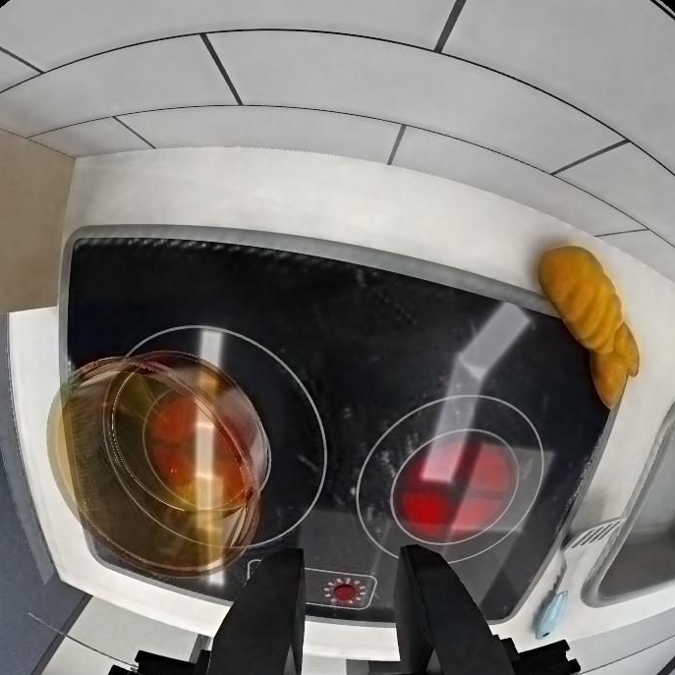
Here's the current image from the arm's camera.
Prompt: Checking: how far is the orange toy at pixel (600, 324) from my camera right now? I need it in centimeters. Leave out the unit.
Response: 12

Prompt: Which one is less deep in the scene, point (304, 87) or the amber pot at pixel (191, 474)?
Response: point (304, 87)

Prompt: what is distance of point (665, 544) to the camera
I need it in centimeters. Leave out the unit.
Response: 20

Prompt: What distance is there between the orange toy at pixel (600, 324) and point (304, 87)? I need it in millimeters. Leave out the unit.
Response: 136

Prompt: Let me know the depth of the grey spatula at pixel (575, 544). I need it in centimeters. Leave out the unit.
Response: 14

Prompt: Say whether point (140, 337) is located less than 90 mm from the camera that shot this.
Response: nope

